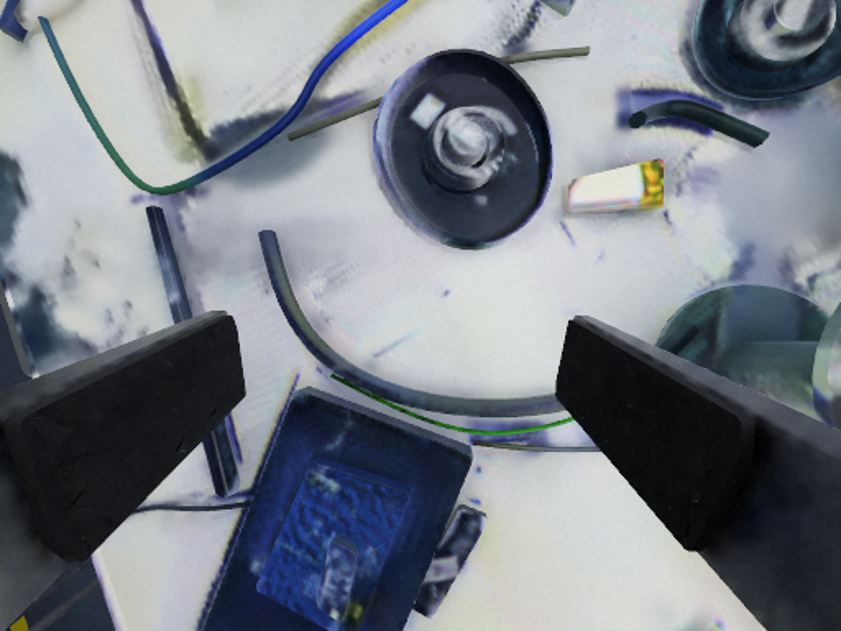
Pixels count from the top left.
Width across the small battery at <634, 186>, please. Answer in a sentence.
The real width of the small battery at <634, 186> is roughly 20 mm.
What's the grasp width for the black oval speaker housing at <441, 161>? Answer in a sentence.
The black oval speaker housing at <441, 161> is approximately 81 mm in width.
